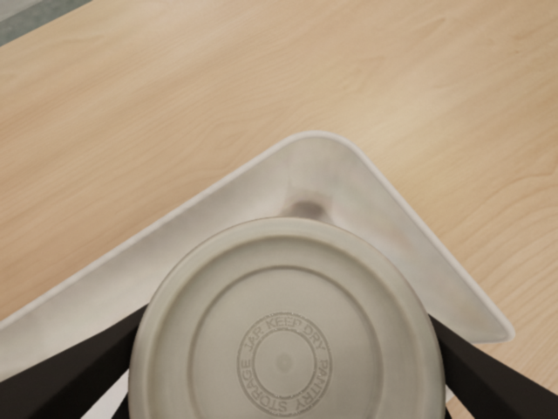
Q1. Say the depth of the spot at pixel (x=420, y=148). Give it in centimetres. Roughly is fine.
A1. Maybe 23 centimetres.

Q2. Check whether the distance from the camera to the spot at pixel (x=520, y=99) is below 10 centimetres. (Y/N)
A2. N.

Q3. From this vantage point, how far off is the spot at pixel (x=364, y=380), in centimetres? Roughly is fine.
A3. About 8 centimetres from the camera.

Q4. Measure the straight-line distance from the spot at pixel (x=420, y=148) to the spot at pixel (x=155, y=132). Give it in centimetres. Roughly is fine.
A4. Close to 22 centimetres.

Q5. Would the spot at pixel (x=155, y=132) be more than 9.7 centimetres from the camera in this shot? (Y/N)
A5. Y.

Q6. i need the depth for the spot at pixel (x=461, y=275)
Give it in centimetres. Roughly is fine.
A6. It's roughly 12 centimetres from the lens.

